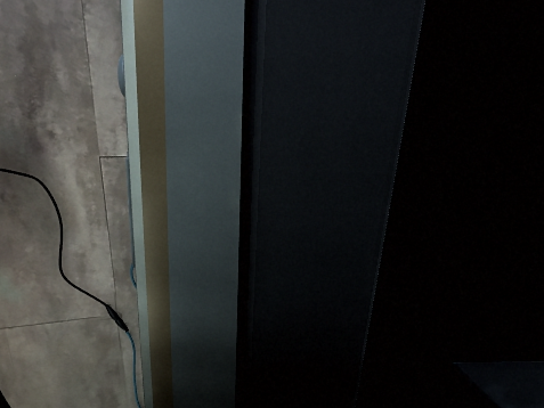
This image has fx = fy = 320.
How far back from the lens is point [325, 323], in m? 0.07 m
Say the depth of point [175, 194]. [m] 0.05 m
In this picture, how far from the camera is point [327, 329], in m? 0.07 m
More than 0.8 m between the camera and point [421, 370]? nope
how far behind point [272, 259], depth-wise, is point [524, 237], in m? 0.59 m
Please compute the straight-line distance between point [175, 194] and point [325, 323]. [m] 0.04 m
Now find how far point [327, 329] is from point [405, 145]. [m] 0.92 m
